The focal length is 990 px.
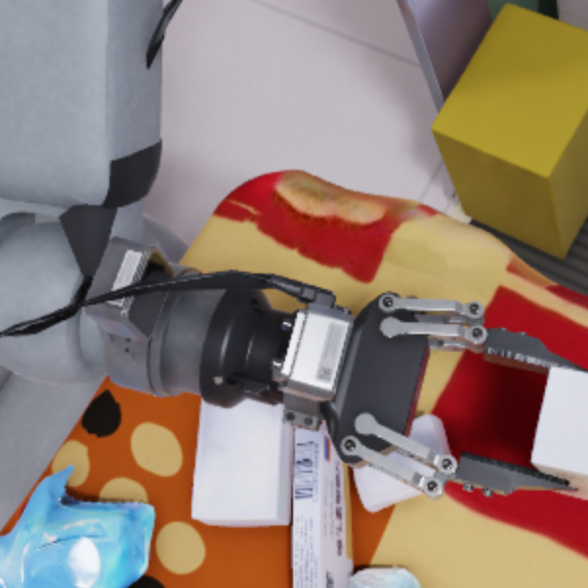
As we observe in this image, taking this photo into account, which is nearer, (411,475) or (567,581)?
(411,475)

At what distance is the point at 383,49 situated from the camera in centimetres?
137.3

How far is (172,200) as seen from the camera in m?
1.401

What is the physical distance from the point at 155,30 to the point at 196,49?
38.66 inches

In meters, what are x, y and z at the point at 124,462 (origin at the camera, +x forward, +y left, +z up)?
(0.715, 0.121, -0.119)

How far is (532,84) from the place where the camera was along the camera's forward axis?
1.010 m

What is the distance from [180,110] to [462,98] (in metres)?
0.545

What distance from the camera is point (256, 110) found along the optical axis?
140.6 centimetres

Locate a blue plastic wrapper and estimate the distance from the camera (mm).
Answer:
(94, 551), 658 mm

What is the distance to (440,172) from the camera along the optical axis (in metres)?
1.287

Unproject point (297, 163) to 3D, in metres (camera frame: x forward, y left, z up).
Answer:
(1.358, -0.006, 0.181)

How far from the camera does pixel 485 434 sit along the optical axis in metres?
0.643

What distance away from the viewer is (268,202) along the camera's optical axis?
74.6 centimetres

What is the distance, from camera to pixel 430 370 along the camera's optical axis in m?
0.668

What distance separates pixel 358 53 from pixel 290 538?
2.902 feet

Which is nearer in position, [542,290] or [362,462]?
[362,462]

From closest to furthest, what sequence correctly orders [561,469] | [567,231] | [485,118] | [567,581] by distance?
[561,469] → [567,581] → [485,118] → [567,231]

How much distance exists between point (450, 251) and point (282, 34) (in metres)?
0.834

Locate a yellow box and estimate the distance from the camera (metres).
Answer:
(544, 71), 1.010 metres
